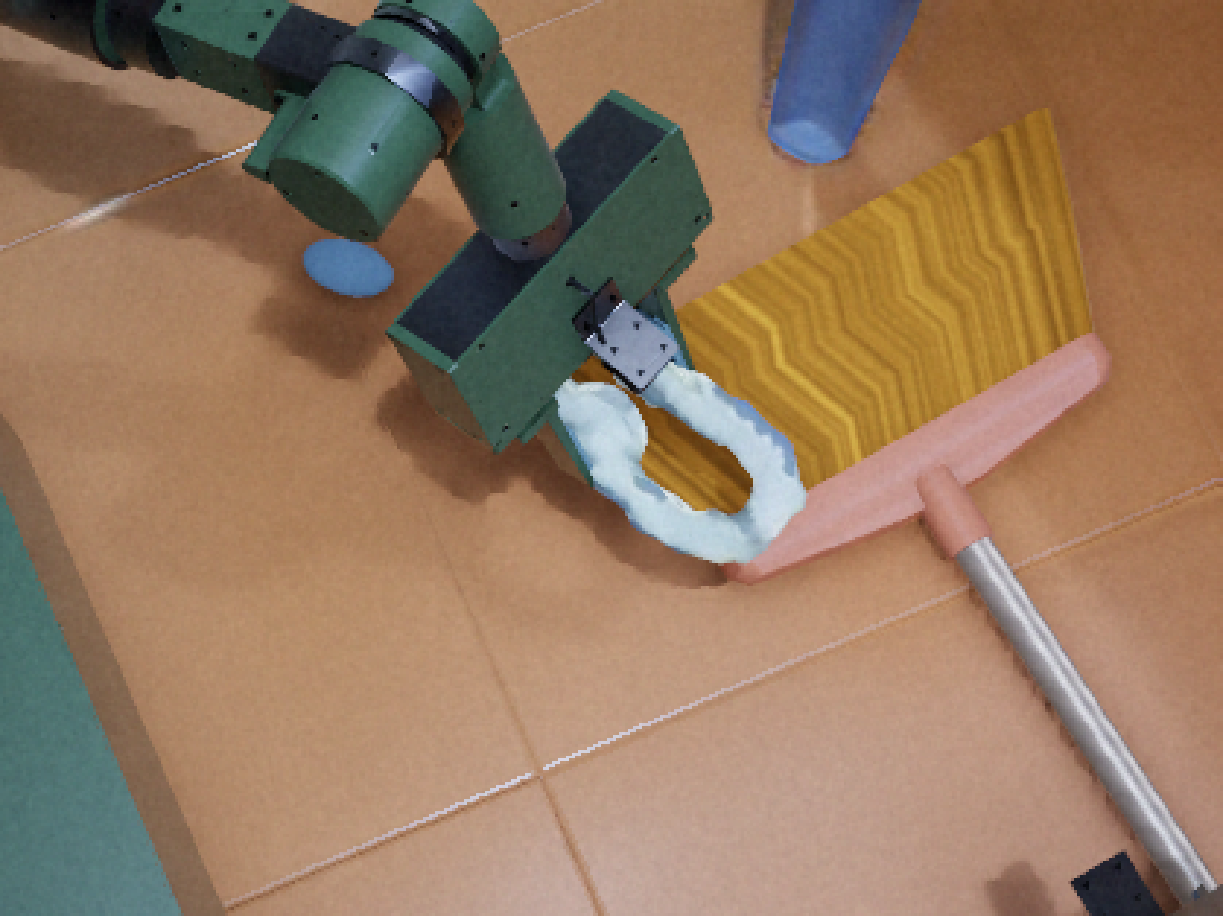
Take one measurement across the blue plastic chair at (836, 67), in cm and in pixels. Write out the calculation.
Physical span ≈ 5.6 cm
Edge pixels: (785, 43), (878, 88)
Span in the image = √((878 − 785)² + (88 − 43)²) = 103 px
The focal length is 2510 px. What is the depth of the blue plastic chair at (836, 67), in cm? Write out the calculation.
Distance from the camera = focal length × physical span ÷ span in the image = 2510 × 5.6 ÷ 103 = 136.5 cm
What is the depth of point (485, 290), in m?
1.098
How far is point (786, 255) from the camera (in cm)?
136.2
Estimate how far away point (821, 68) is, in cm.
136.1
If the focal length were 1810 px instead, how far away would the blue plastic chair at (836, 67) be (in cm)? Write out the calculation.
Distance from the camera = focal length × physical span ÷ span in the image = 1810 × 5.6 ÷ 103 = 98.4 cm
